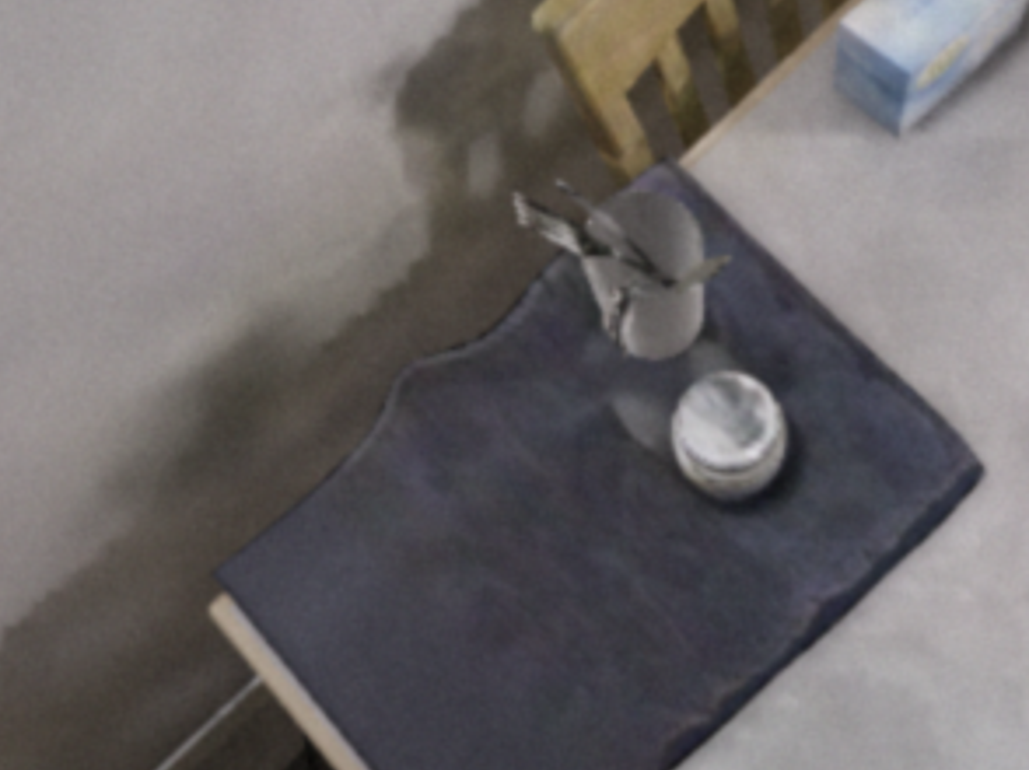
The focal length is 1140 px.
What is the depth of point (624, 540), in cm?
75.3
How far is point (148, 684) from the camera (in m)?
1.23
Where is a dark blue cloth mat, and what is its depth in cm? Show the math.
Location: (505, 715)
Edges: (347, 738), (829, 311)
Span in the image = √((829 - 347)² + (738 - 311)²) = 644 px
Real span ≈ 42.7 cm
Distance = focal length × real span / span in the image = 1140 × 42.7 / 644 = 75.6 cm
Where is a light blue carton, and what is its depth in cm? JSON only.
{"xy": [936, 22], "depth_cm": 78.2}
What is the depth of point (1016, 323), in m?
0.78
